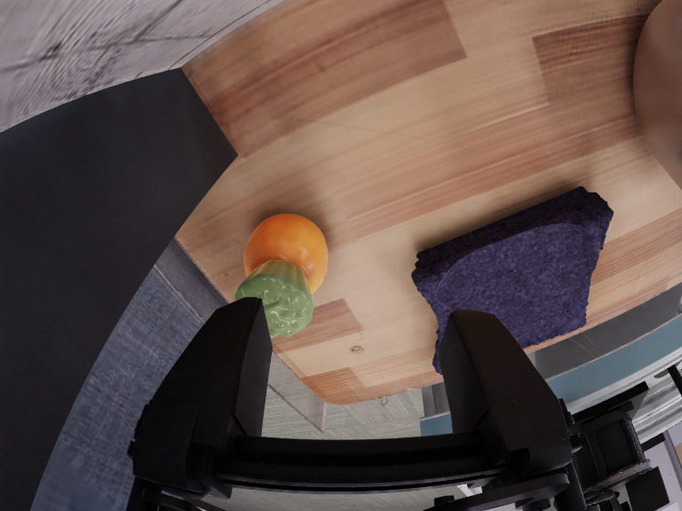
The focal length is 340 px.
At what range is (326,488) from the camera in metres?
0.057

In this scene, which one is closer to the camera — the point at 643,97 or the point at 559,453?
the point at 559,453

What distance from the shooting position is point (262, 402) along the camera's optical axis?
8.1 cm

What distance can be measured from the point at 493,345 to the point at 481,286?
8.8 cm

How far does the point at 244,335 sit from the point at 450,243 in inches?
4.38

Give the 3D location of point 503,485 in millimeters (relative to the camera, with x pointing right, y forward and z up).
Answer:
(34, 54, -48)

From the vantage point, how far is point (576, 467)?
0.869 ft

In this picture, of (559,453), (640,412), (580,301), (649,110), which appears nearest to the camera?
(559,453)

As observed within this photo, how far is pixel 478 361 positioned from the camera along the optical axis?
0.069 meters

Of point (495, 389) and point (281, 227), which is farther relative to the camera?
point (281, 227)

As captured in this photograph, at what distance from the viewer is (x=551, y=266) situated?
0.143m

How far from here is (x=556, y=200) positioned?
0.447ft

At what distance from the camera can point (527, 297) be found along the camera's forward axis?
15.7 cm

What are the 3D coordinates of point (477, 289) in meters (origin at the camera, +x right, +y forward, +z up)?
(0.067, 0.156, -0.017)

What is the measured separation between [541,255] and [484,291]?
0.110 ft

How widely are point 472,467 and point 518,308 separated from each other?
0.129m

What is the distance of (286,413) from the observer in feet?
4.301

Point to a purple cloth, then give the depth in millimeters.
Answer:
(560,241), 134 millimeters
